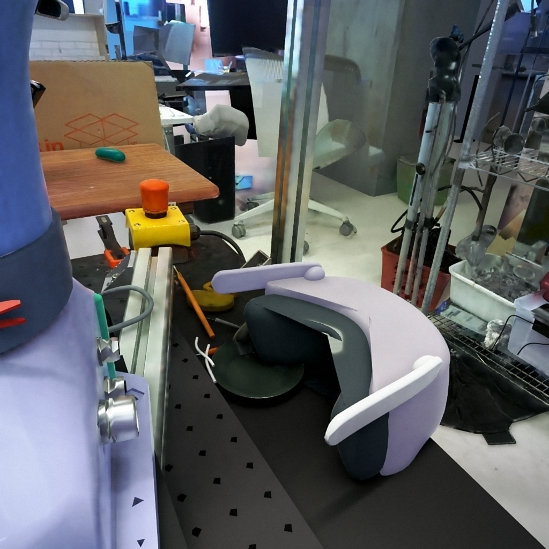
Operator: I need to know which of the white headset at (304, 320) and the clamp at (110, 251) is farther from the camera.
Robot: The clamp
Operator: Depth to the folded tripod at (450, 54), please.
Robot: 127 centimeters
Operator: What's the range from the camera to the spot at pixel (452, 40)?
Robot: 126 centimeters
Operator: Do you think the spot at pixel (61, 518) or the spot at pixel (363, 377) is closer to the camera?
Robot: The spot at pixel (61, 518)
